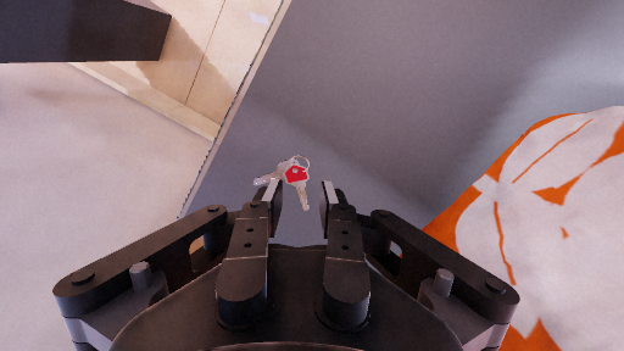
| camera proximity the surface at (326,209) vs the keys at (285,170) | the surface at (326,209) |
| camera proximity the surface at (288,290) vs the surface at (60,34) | the surface at (288,290) |
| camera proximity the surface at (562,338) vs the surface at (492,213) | the surface at (562,338) |
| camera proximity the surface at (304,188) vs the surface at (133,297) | the surface at (133,297) |
